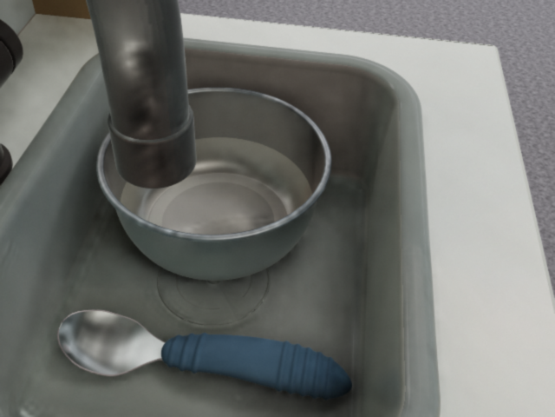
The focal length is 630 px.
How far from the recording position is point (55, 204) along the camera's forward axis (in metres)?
0.295

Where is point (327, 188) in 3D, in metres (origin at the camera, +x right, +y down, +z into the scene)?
(0.030, -0.012, 0.376)

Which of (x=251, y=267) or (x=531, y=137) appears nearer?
(x=251, y=267)

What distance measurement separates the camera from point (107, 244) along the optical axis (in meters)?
0.338

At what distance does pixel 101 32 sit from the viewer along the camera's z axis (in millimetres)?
144

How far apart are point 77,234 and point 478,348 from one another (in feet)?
0.670

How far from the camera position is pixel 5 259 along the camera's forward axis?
0.256 meters

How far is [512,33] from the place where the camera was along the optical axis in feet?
5.455

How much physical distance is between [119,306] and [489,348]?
0.577ft

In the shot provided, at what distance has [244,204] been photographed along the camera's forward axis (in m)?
0.362

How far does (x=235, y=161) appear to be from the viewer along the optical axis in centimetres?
38.1

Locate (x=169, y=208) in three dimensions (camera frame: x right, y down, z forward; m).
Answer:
(-0.061, 0.000, 0.357)

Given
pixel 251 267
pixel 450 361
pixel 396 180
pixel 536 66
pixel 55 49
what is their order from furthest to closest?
pixel 536 66 → pixel 55 49 → pixel 251 267 → pixel 396 180 → pixel 450 361

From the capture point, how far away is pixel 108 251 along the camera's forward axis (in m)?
0.335

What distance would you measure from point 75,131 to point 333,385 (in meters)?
0.172

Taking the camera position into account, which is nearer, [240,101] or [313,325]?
[313,325]

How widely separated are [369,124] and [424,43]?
65 millimetres

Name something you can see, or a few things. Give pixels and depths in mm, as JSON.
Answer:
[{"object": "blue handled spoon", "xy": [135, 347], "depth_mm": 292}]
